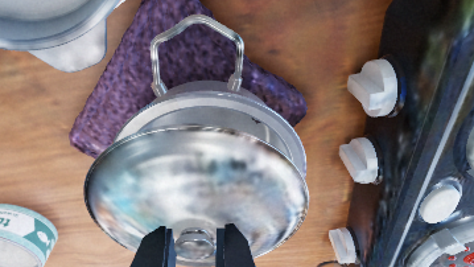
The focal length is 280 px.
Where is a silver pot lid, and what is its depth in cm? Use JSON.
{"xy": [182, 185], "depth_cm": 10.1}
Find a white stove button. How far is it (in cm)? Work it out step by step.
Position in the image: (432, 205)
Edges: (423, 219), (455, 187)
Size in the image = sqrt((455 - 423)**2 + (219 - 187)**2) = 45 px
Real size ~ 2.5 cm
Depth = focal length * real size / size in the image = 280 * 2.5 / 45 = 15.6 cm
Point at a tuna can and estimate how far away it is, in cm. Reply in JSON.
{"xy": [1, 234], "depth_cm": 20.3}
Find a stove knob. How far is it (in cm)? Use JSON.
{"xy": [374, 81], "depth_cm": 13.5}
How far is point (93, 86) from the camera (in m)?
0.158
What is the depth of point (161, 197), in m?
0.104
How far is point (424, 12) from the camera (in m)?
0.110
